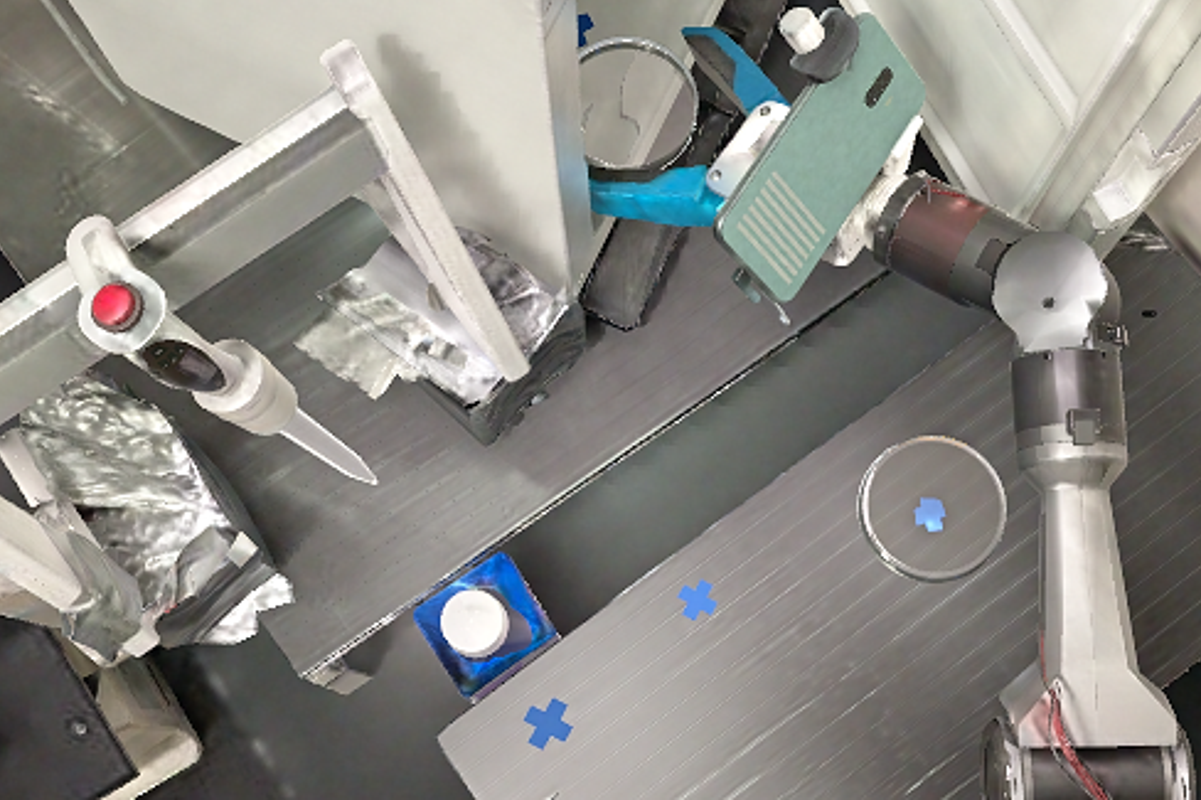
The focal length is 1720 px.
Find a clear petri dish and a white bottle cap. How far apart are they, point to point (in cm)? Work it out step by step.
Clear petri dish: pixel (914, 513), depth ≈ 109.6 cm
White bottle cap: pixel (478, 611), depth ≈ 105.8 cm
Difference across the image ≈ 28.0 cm
Depth difference = 109.6 − 105.8 = 3.8 cm
Total distance = √(difference across the image² + depth difference²) = √(28.0² + 3.8²) = 28.3 cm
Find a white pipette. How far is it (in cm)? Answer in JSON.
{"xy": [114, 316], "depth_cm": 73.2}
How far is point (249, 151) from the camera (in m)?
0.768
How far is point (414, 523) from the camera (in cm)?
110.8
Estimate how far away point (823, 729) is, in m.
1.070
